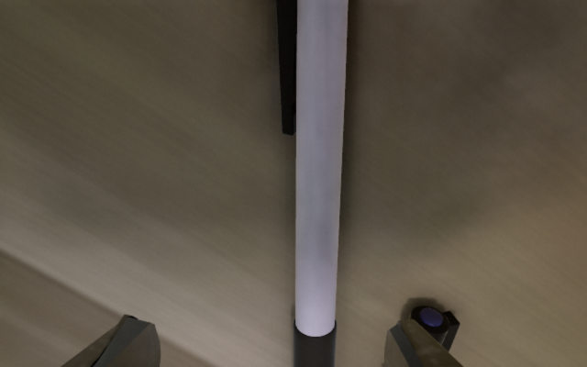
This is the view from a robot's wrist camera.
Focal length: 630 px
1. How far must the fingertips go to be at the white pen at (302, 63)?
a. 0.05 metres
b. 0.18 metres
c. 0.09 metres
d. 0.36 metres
a.
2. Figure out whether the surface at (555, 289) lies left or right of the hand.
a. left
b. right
b.
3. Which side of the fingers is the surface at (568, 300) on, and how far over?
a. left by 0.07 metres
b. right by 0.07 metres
b.
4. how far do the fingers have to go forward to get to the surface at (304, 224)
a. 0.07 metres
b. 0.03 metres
b.
